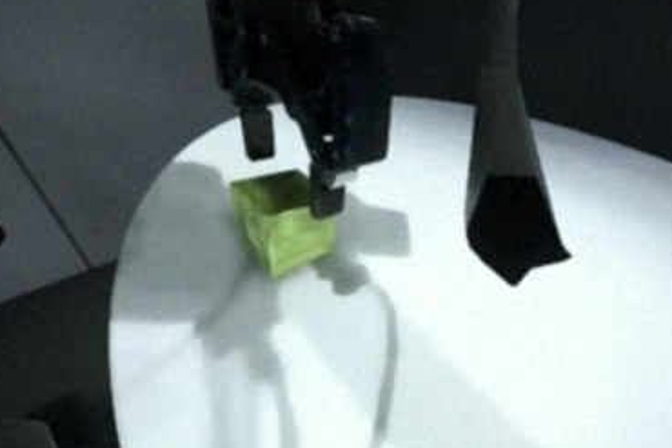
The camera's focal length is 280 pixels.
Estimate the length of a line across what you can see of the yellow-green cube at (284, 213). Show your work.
Real size: about 7.6 cm
Endpoints: (276, 172), (295, 268)
Size in the image = sqrt((295 - 276)^2 + (268 - 172)^2) = 98 px
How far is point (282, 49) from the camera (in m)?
0.134
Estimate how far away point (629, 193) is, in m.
0.461
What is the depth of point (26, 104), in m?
0.736
